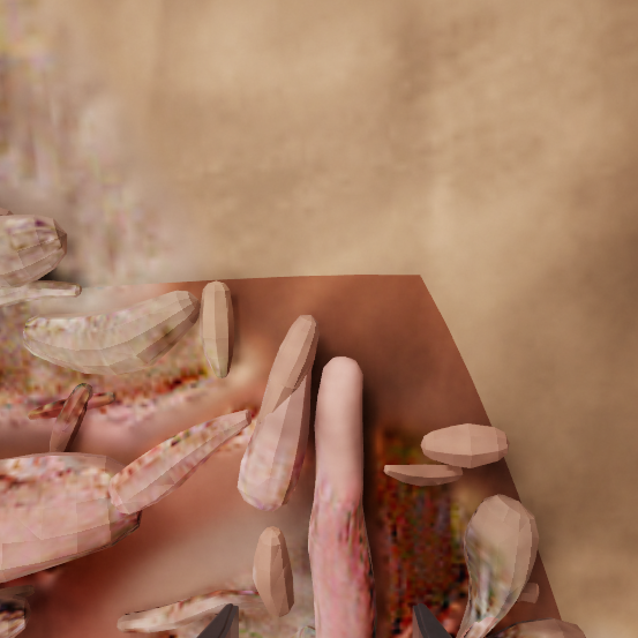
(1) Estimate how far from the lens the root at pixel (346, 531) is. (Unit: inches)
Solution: Depth: 7.2 in.
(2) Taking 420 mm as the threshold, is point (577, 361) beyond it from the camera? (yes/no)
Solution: No.
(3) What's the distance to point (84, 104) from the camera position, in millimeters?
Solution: That's 175 mm.
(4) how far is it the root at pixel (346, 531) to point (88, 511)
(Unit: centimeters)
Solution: About 5.6 cm.
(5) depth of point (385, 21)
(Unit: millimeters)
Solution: About 169 mm.
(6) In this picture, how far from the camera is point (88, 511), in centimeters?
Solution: I'd estimate 17.1 cm.
